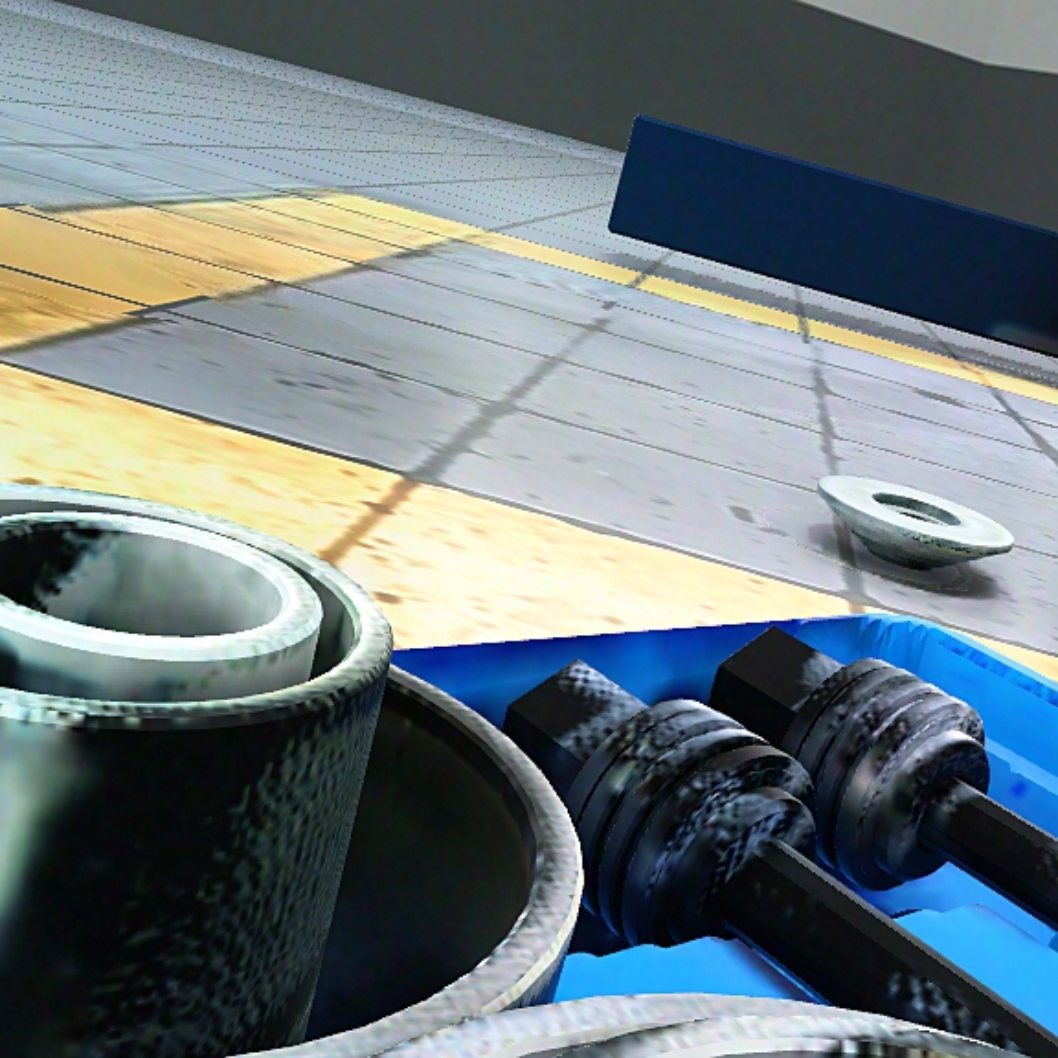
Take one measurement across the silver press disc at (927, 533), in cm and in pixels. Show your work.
Actual span: about 6.4 cm
Opposite edges: (826, 503), (997, 554)
Span in the image = sqrt((997 - 826)^2 + (554 - 503)^2) = 178 px
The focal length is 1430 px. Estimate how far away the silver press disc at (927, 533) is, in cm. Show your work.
Distance = focal length * actual span / span in the image = 1430 * 6.4 / 178 = 51.4 cm
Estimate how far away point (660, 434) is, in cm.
65.7
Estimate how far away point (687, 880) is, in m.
0.17
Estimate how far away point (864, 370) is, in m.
1.10
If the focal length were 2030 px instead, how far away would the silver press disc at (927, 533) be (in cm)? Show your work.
Distance = focal length * actual span / span in the image = 2030 * 6.4 / 178 = 73.0 cm
